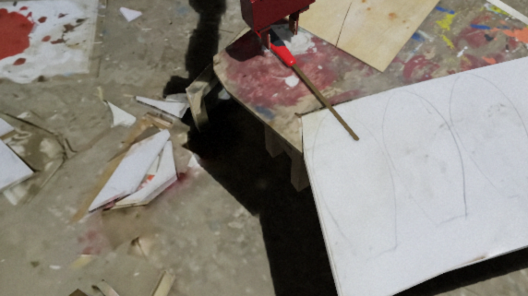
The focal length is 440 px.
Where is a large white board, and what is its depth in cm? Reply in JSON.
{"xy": [416, 208], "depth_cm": 75.9}
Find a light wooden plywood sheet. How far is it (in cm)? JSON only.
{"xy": [350, 10], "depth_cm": 99.3}
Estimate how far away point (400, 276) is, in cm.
71.2
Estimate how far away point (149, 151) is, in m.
1.27
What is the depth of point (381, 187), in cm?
77.7
